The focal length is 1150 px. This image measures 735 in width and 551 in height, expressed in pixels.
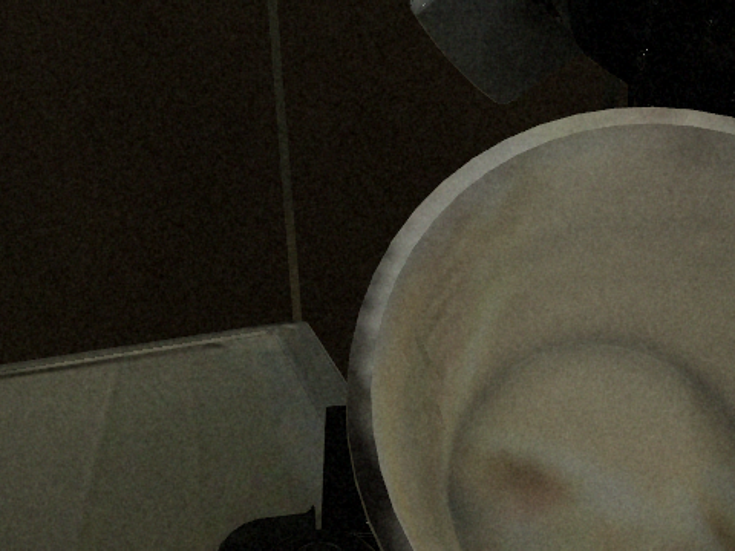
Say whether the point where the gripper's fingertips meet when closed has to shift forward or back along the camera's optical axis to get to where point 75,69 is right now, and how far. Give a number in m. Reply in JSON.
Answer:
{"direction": "forward", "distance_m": 1.149}

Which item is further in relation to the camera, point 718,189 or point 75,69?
point 75,69

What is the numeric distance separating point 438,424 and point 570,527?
0.079ft

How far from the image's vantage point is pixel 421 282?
13.0 centimetres

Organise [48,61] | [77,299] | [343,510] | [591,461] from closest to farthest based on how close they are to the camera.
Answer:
[343,510] < [591,461] < [48,61] < [77,299]

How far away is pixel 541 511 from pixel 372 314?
51 millimetres

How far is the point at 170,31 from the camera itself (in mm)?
1337

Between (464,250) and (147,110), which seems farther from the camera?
(147,110)

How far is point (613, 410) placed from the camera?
0.162 m

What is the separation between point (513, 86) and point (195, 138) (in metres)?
0.932

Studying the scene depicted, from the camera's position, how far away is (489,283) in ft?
0.475

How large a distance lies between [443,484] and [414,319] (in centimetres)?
3.3

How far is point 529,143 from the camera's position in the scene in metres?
0.129

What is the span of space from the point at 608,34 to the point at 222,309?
3.559 ft

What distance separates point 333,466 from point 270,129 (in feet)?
4.233

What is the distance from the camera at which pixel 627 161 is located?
0.135 metres

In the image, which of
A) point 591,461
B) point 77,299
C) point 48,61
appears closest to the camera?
point 591,461

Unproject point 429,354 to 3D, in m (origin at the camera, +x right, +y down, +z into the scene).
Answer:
(0.008, 0.010, 0.140)

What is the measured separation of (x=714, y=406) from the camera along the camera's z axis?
16.2cm

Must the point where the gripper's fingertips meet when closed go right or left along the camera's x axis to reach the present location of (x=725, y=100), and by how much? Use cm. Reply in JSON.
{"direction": "right", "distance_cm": 8.8}

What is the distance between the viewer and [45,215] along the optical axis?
53.45 inches

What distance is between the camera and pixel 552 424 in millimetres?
161

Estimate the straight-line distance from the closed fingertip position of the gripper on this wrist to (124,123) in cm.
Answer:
124.2

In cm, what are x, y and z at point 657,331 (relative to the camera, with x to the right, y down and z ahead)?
(4.1, 0.8, 16.1)

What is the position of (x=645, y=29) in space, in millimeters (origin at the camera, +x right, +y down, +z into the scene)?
(100, -89, 412)

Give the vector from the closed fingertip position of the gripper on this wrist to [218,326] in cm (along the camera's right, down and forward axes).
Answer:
(-22.1, 4.1, 130.0)
